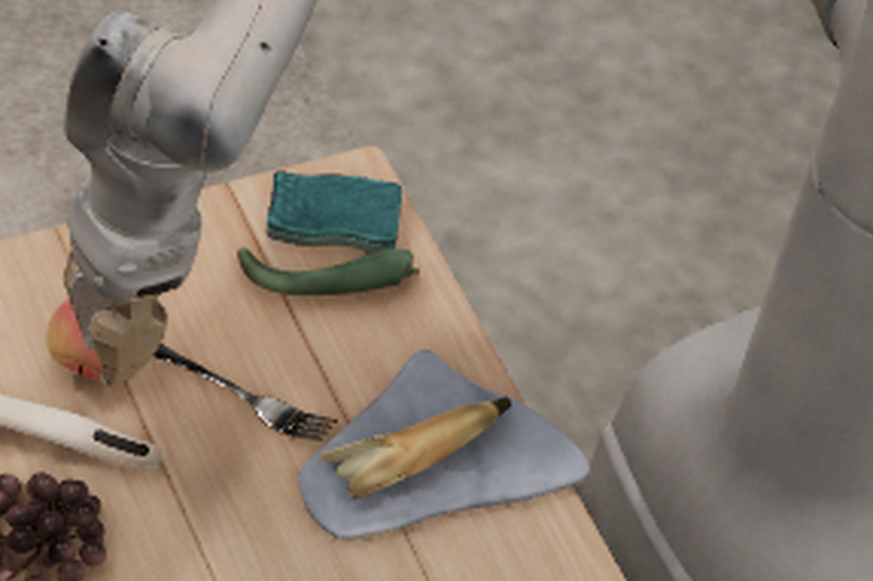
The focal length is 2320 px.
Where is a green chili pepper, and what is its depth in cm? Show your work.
Pixel: (378, 266)
Opposite edges: (240, 270), (419, 273)
Apparent size = sqrt((419 - 240)^2 + (273 - 270)^2) = 179 px
Physical size: about 15.2 cm
Distance from the camera = focal length * physical size / apparent size = 2320 * 15.2 / 179 = 197.0 cm
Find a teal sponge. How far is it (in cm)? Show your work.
Pixel: (311, 199)
Opposite edges: (271, 205), (397, 216)
Apparent size = sqrt((397 - 271)^2 + (216 - 205)^2) = 126 px
Physical size: about 11.0 cm
Distance from the camera = focal length * physical size / apparent size = 2320 * 11.0 / 126 = 202.5 cm
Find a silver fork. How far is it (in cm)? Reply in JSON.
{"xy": [278, 421], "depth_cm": 190.1}
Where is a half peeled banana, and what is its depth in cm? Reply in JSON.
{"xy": [387, 454], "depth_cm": 185.6}
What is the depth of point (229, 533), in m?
1.82
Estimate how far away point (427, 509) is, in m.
1.86
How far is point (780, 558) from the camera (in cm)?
210.9
